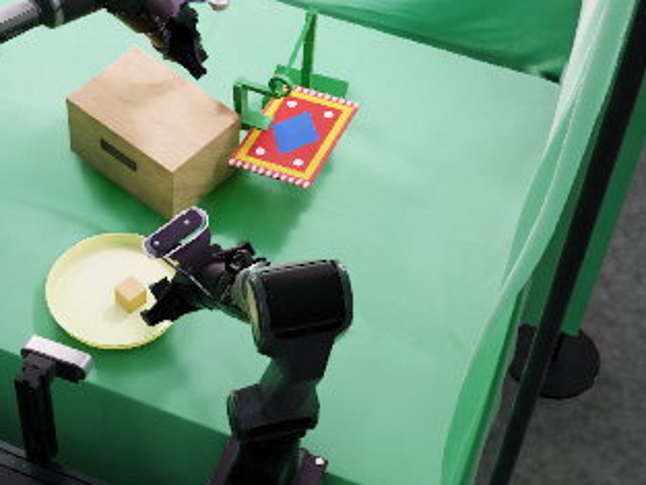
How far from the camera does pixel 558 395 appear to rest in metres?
2.869

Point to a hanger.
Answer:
[246, 122]

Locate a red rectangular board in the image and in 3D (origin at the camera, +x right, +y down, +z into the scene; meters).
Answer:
(300, 137), at (-0.031, -0.144, 2.106)

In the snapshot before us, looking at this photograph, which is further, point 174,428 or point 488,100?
point 488,100

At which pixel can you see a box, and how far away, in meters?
[147,139], 2.060 meters

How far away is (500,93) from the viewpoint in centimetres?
230.7

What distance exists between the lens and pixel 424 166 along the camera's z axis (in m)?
2.209

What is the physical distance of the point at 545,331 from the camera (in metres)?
1.491

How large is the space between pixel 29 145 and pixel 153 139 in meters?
0.227

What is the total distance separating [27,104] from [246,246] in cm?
50.3

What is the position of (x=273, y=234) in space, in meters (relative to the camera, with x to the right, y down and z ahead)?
(-0.068, -0.011, 2.110)

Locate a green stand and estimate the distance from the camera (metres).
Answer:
(308, 54), 2.188 metres

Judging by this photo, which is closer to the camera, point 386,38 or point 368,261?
point 368,261

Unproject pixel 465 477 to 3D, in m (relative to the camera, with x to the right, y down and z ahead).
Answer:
(0.174, 0.289, 1.901)

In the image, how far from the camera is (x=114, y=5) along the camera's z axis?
1909mm

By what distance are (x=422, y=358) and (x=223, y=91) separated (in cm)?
53.7

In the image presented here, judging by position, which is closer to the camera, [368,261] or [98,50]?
[368,261]

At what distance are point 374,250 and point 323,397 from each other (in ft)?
0.817

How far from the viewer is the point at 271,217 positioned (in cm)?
212.8

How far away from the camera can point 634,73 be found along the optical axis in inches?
47.73

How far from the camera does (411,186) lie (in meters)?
2.184
